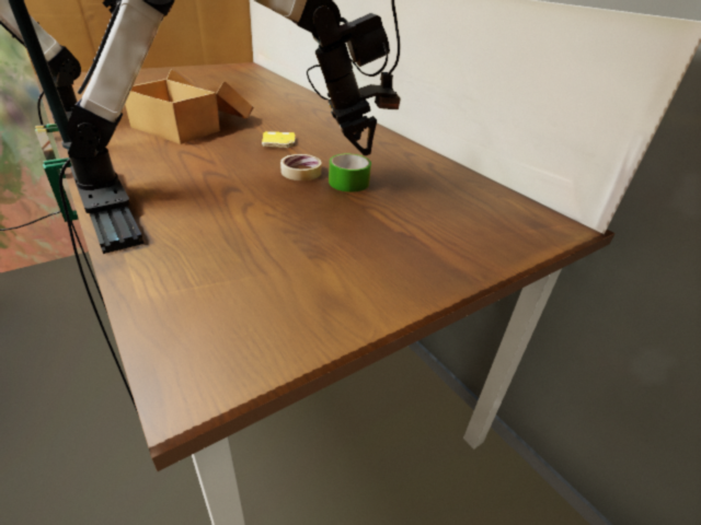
**Question:** Say whether the green tape roll near <357, 170> is located less than 1000 millimetres from the camera that shot this.
1. No
2. Yes
**Answer:** 2.

**Question:** Estimate the distance that separates the beige tape roll near <307, 172> and the cardboard box near <185, 111>.
1. 883 millimetres
2. 568 millimetres
3. 366 millimetres
**Answer:** 3.

**Question:** Estimate the true distance between point <510, 187> and the green tape roll near <357, 170>.
1. 506 millimetres
2. 357 millimetres
3. 716 millimetres
**Answer:** 2.

**Question:** Compute the depth of point <480, 287> in camera coordinates.
1. 300 millimetres
2. 642 millimetres
**Answer:** 2.

